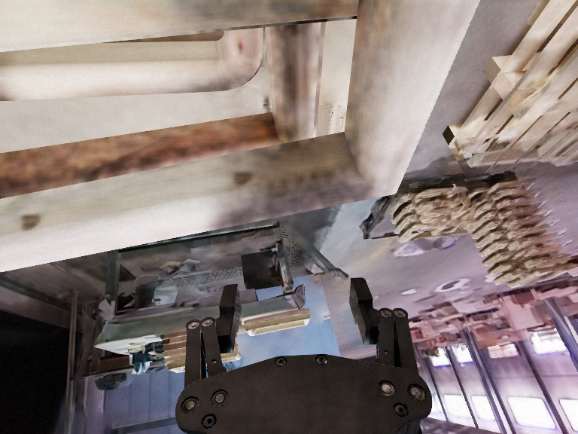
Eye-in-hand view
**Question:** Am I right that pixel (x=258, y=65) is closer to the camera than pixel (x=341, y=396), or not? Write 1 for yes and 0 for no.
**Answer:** 0

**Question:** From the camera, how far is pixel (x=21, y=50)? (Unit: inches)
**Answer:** It's roughly 10.2 inches from the lens.

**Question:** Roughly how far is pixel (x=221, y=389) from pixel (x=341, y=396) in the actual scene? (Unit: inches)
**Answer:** approx 1.7 inches

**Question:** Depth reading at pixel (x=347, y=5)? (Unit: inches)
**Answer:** Maybe 5.0 inches.

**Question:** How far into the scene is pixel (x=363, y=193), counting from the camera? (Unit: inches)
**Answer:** The camera is 7.4 inches from pixel (x=363, y=193).

